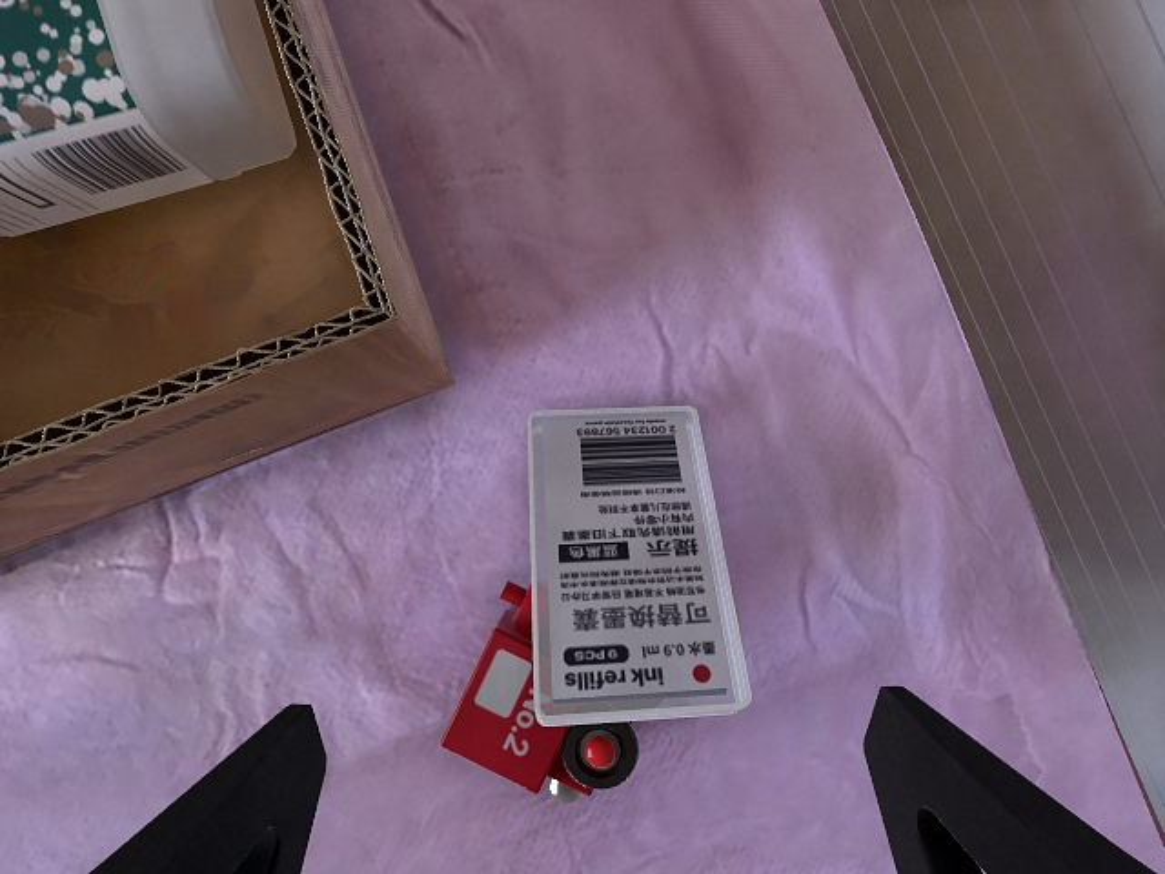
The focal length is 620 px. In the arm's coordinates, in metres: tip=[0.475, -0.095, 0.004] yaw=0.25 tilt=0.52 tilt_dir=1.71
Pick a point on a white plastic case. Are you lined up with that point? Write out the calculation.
White plastic case: pixel (634, 656)
Where the gripper would land: (574, 617)
Offset right in the image: about 0.015 m
Offset up in the image: about -0.008 m
Image right, in the arm's axes = (cos(yaw), sin(yaw)) = (cos(0.25), sin(0.25)) = (0.969, 0.247)
Image up, in the arm's axes = (-sin(yaw), cos(yaw)) = (-0.247, 0.969)
Move = offset right * image right + offset up * image up = 0.015 * (0.969, 0.247) + (-0.008) * (-0.247, 0.969) = (0.017, -0.004) m
Target = tip + move = (0.475, -0.095) + (0.017, -0.004) = (0.492, -0.099) m
Distance to move = sqrt(0.017^2 + (-0.004)^2) = 0.017 m
Lined up (within 0.02 m)? 0.017 < 0.02, so yes
